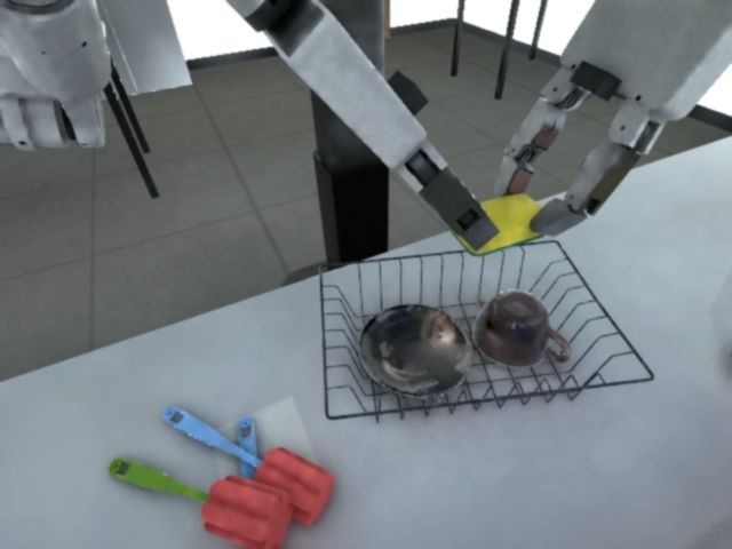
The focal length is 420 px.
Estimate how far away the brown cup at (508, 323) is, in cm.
55.6
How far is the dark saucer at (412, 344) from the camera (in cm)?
57.0
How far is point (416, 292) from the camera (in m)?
0.688
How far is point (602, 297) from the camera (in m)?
0.666
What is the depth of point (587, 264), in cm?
72.3
